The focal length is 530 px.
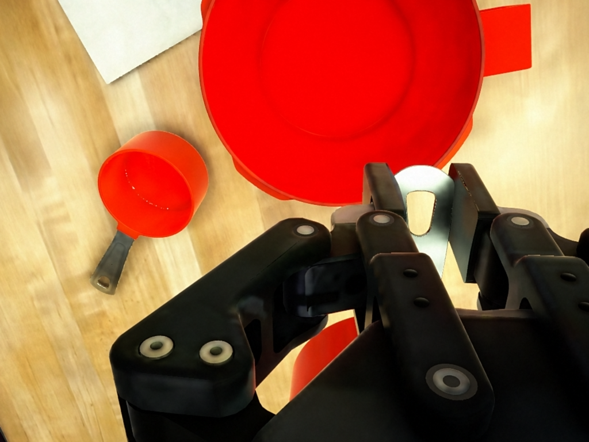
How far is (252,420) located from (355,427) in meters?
0.018

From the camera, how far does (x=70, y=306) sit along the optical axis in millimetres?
396

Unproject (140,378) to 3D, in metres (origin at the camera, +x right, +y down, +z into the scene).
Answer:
(-0.024, 0.024, 0.082)

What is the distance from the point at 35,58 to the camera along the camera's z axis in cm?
33.7

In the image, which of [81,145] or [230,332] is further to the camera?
[81,145]

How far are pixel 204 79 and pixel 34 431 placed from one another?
347mm

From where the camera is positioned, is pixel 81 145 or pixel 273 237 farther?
pixel 81 145

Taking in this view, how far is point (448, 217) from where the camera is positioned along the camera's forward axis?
0.161 meters

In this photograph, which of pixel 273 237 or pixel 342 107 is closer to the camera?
pixel 273 237

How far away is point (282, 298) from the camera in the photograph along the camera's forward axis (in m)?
0.134

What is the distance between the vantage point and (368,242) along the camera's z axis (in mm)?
116

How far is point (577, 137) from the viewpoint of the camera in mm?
339

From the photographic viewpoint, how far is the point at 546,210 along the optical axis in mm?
356

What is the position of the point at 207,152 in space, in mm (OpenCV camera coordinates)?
(-58, -46, 353)

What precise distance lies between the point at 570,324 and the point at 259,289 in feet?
0.179

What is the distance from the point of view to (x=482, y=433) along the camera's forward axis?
2.83 inches

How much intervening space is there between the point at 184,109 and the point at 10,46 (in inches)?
4.57

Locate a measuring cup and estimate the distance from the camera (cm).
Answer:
(159, 192), 35.7 cm
